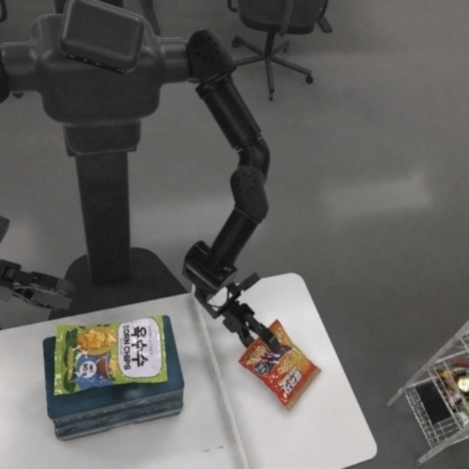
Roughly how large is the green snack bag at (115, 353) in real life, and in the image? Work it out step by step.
Physical size ~ 24.2 cm
Edges: (55, 360), (164, 349)
Apparent size = sqrt((164 - 55)**2 + (360 - 349)**2) = 110 px
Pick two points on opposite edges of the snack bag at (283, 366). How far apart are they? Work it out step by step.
Physical size ~ 19.6 cm
Edges: (256, 339), (306, 389)
Apparent size = sqrt((306 - 256)**2 + (389 - 339)**2) = 71 px
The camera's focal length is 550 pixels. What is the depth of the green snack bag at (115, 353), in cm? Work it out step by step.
Depth = focal length * physical size / apparent size = 550 * 24.2 / 110 = 121.0 cm
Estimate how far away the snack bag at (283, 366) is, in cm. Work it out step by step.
Depth = focal length * physical size / apparent size = 550 * 19.6 / 71 = 151.8 cm
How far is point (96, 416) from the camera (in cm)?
126.5
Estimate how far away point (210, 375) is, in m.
1.49
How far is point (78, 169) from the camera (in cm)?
160.6
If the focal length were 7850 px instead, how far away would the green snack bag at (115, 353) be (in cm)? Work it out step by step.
Depth = focal length * physical size / apparent size = 7850 * 24.2 / 110 = 1727.0 cm
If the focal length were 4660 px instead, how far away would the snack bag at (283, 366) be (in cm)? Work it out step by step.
Depth = focal length * physical size / apparent size = 4660 * 19.6 / 71 = 1286.4 cm
